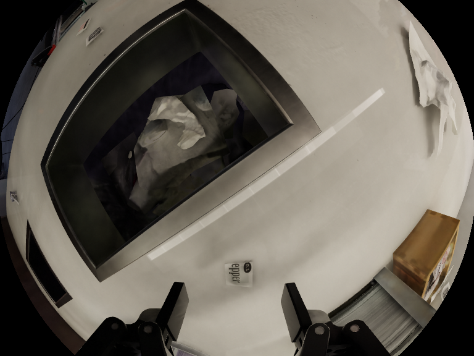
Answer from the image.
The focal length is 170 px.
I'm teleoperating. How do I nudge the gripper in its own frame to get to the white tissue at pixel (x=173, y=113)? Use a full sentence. Move the gripper 11.7 centimeters left, 17.3 centimeters up and 20.1 centimeters forward.
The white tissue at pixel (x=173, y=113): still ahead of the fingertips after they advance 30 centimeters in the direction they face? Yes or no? no
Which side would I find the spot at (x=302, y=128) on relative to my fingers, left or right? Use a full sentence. To reach the spot at (x=302, y=128), the hand has to go right.
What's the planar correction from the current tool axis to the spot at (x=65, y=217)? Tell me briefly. You'd move 20.9 centimeters left and 2.6 centimeters up.
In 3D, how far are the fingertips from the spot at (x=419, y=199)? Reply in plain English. Straight-line range from the fingertips to the spot at (x=419, y=199): 23.5 centimeters.
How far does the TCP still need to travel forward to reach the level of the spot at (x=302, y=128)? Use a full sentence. The forward distance from the fingertips along the gripper's pointing direction to the spot at (x=302, y=128) is 2.2 centimeters.
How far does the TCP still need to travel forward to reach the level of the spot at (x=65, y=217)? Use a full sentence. Measured along the approach axis, the fingertips are short of the spot at (x=65, y=217) by 2.5 centimeters.
